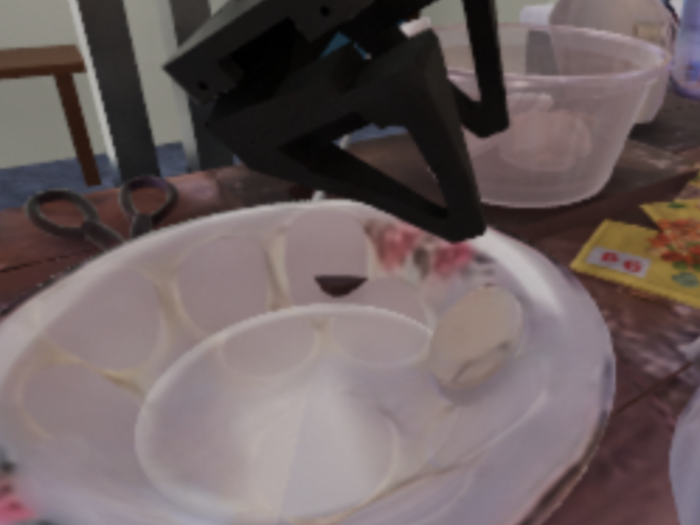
Checking the slice located at (476, 321) against point (364, 259), the one with less depth is the slice located at (476, 321).
The depth of point (175, 203) is 404mm.
The distance from the camera to point (74, 346) is 249mm.
Point (186, 141) appears at a camera distance of 890mm.
The distance from the camera to point (361, 467) is 208mm.
Ranking point (215, 363) and point (68, 473) by depth, the farther comes out as point (215, 363).
